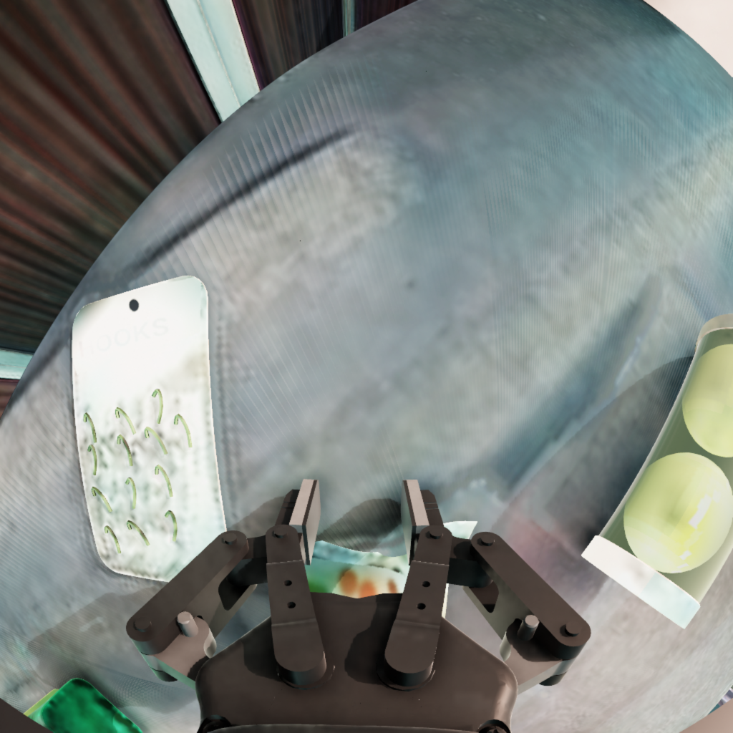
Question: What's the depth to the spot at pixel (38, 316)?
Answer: approximately 50.0 centimeters

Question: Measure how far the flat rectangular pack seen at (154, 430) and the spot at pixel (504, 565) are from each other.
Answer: approximately 17.5 centimeters

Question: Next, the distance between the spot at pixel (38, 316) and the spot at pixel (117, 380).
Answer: approximately 56.9 centimeters

